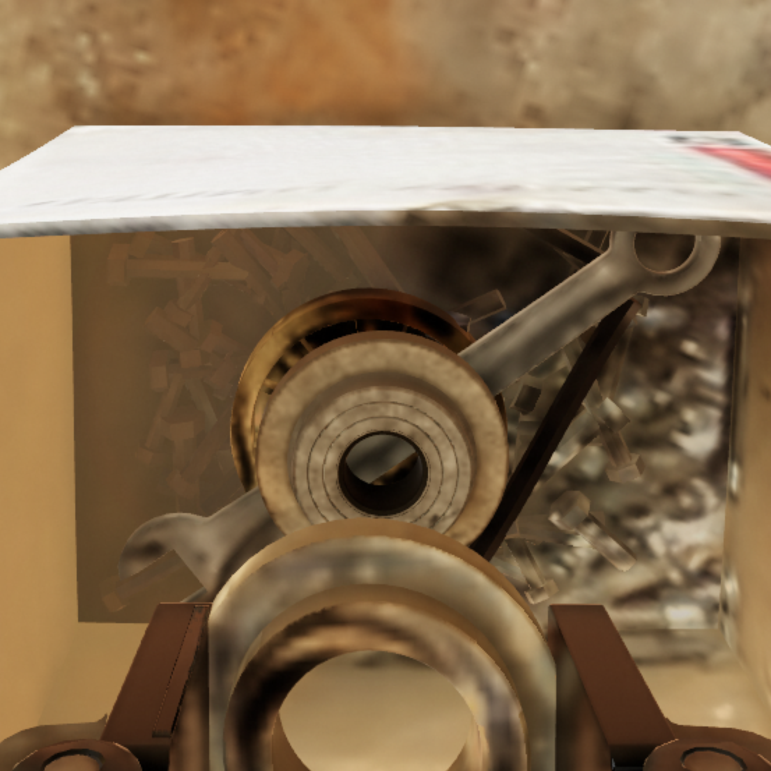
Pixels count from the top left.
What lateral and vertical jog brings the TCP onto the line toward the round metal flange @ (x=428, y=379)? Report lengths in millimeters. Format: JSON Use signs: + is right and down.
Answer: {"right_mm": 13, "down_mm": -12}
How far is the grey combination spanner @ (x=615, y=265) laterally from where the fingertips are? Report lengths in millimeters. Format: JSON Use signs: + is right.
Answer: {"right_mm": 56}
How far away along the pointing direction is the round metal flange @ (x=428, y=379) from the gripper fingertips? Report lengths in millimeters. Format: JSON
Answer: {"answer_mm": 119}
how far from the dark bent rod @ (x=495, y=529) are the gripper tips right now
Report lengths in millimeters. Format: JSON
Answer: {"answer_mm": 148}
